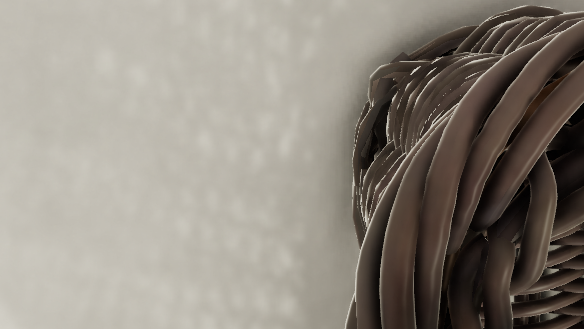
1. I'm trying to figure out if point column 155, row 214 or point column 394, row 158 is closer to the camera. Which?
Point column 394, row 158
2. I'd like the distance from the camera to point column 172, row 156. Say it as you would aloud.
One hundred ninety-two millimetres
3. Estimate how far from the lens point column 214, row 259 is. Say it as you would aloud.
Two hundred two millimetres
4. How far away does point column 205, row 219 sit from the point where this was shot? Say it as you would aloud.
One hundred ninety-eight millimetres
